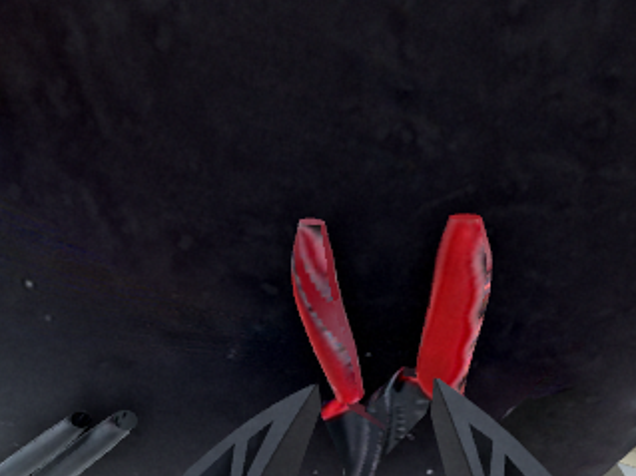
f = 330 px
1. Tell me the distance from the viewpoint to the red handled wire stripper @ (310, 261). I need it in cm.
The red handled wire stripper @ (310, 261) sits about 10.6cm away.
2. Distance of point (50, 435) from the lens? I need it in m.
Close to 0.167m.
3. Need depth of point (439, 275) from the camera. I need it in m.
0.101m from the camera.
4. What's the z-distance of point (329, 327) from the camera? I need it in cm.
11.4cm or so.
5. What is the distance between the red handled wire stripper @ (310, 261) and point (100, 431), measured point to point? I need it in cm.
The distance is about 12.8cm.
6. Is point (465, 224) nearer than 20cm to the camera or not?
Yes.
